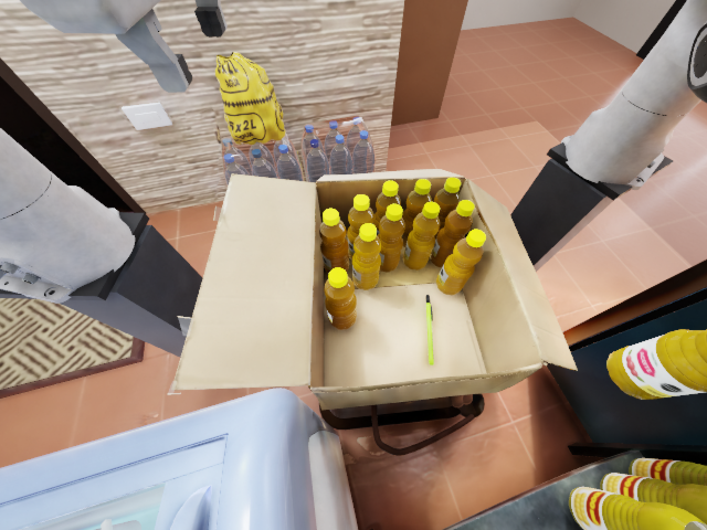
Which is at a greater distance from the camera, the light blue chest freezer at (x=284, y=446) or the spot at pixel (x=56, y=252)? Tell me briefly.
Probably the spot at pixel (x=56, y=252).
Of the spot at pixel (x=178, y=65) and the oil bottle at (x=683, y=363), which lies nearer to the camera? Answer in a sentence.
I'd say the spot at pixel (x=178, y=65).
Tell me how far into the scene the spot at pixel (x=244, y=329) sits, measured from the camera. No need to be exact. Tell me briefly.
Looks like 16in.
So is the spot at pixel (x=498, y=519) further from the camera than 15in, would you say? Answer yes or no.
yes
